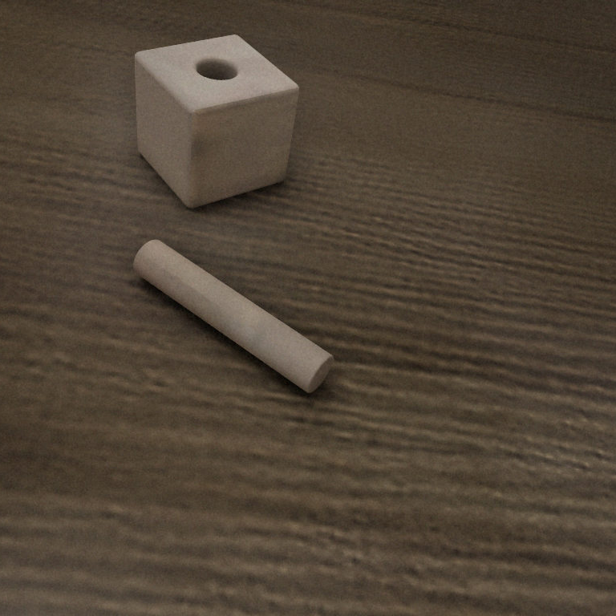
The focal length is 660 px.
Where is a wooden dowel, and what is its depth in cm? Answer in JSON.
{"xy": [174, 278], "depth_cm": 13.8}
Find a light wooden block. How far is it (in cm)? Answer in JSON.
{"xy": [186, 100], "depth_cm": 14.7}
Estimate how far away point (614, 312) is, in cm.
16.4
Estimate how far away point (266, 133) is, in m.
0.163
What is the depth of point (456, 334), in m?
0.151
